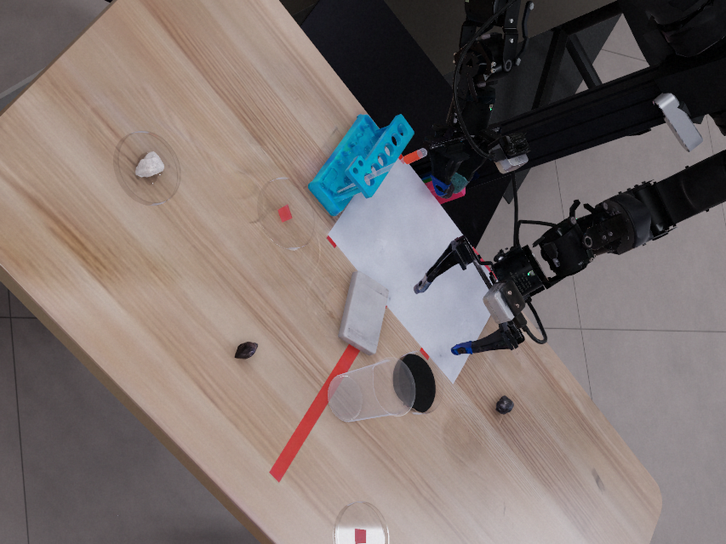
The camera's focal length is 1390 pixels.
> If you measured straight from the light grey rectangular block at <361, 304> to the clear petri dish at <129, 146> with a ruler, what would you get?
0.4 meters.
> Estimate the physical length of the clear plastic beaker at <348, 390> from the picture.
0.1 meters.
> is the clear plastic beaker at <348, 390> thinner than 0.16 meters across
Yes.
